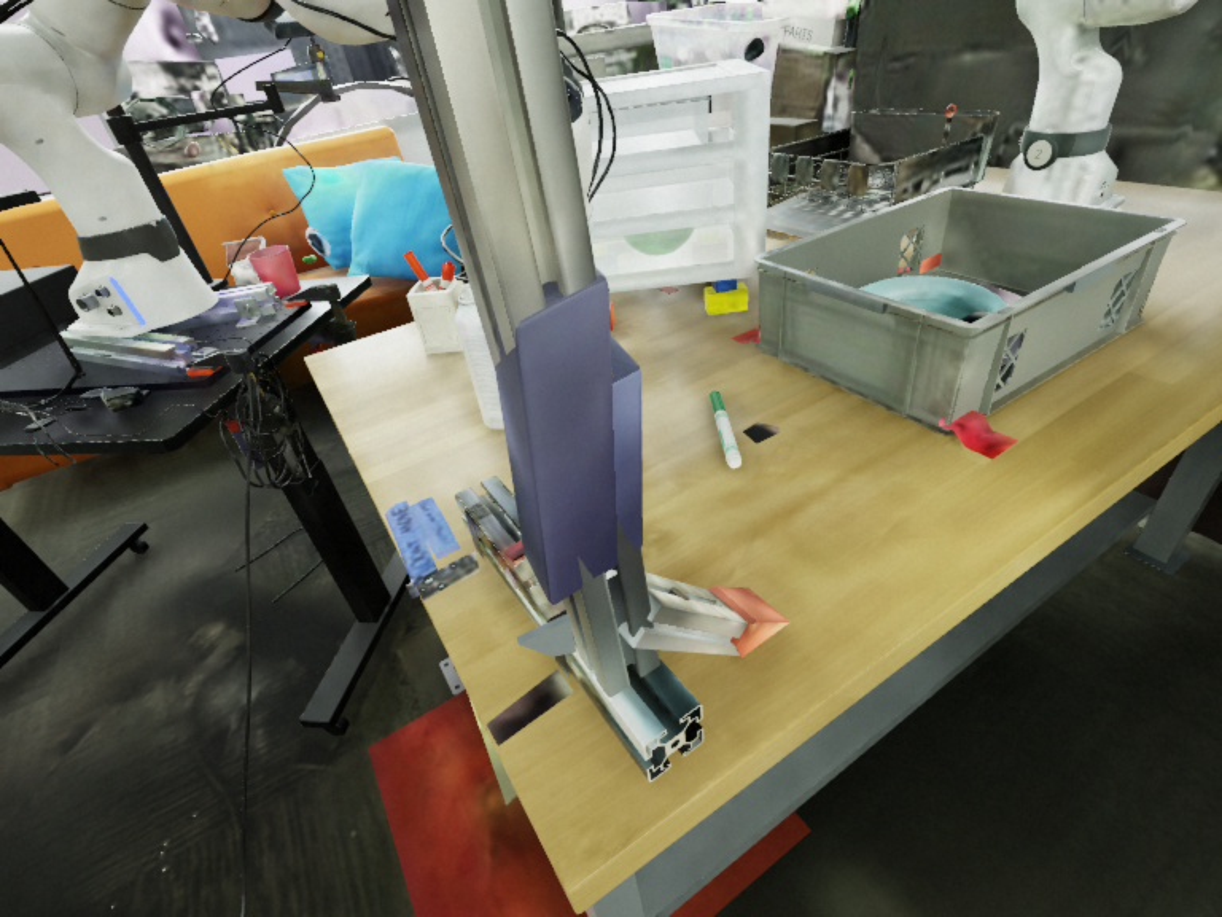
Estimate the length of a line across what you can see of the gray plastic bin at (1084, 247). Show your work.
Physical size ≈ 43.8 cm
Opposite edges: (759, 285), (1121, 334)
Size in pixels = √((1121 − 759)² + (334 − 285)²) = 365 px
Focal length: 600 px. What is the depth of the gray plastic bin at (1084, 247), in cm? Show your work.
Depth = focal length × physical size / size in pixels = 600 × 43.8 / 365 = 72.0 cm
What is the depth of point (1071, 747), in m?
1.07
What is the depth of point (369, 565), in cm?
136.4
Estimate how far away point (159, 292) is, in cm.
92.2
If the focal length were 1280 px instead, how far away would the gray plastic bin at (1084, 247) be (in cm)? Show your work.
Depth = focal length × physical size / size in pixels = 1280 × 43.8 / 365 = 153.6 cm
